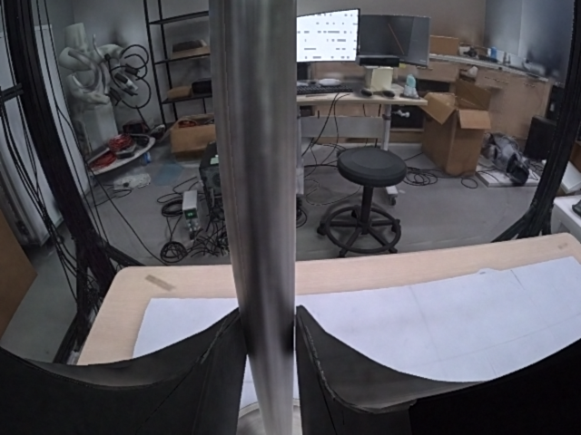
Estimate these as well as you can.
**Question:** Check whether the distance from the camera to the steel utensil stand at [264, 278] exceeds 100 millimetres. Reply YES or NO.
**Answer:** NO.

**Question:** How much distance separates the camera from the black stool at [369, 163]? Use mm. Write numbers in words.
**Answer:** One thousand one hundred eighty-one millimetres.

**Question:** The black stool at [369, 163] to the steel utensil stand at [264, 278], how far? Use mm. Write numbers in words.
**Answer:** One thousand one hundred seventy-five millimetres.

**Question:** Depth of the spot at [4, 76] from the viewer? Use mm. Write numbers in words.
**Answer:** Nine hundred forty-two millimetres.

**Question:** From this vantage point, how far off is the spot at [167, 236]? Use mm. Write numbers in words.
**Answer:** One thousand five hundred eighty-two millimetres.

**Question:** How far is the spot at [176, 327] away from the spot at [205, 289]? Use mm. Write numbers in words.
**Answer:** Ninety-three millimetres.

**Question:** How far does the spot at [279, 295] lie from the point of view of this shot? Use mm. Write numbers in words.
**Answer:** Eighty-four millimetres.

